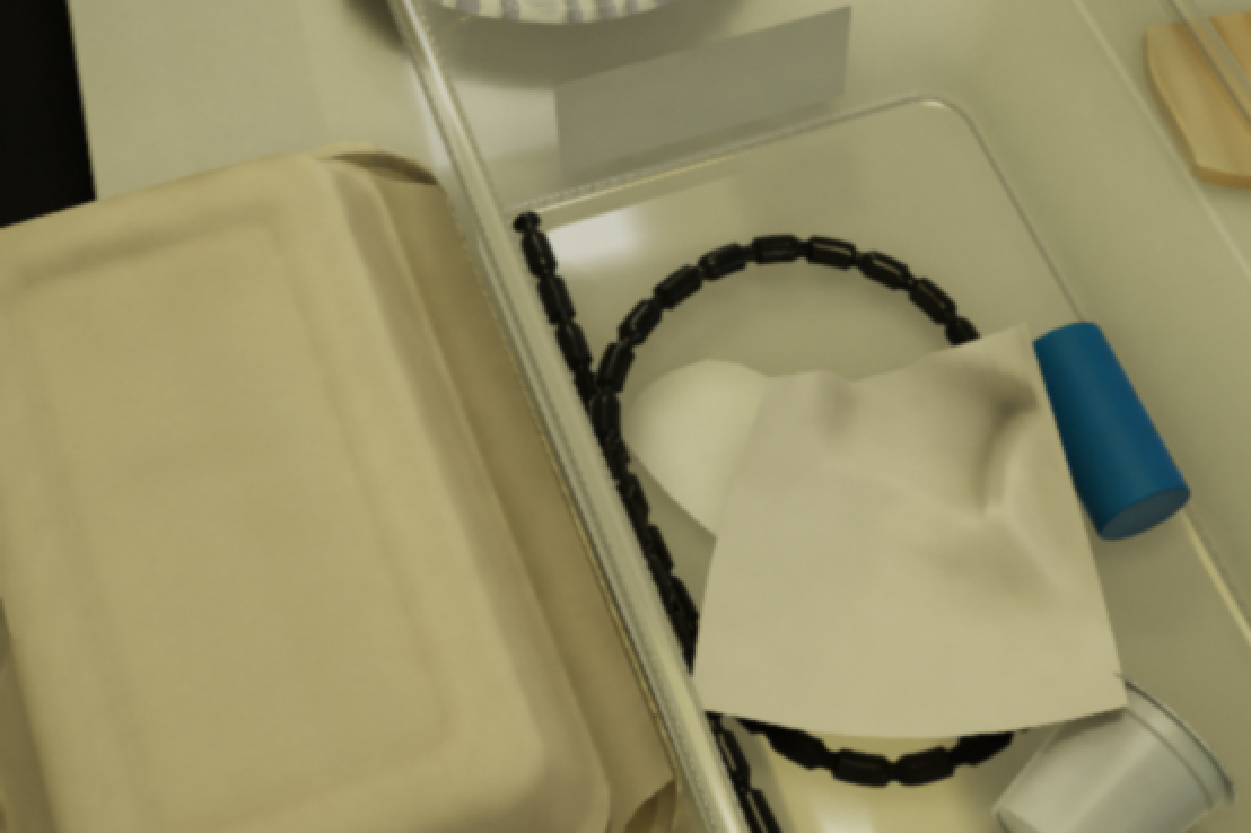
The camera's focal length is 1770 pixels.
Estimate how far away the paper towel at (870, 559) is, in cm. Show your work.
Actual size ≈ 10.6 cm
Edge pixels: (704, 595), (1081, 514)
Size in the image = √((1081 − 704)² + (595 − 514)²) = 386 px
Distance = focal length × actual size / size in the image = 1770 × 10.6 / 386 = 48.6 cm
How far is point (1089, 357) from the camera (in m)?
0.517
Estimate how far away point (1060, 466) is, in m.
0.489
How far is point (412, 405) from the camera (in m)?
0.448
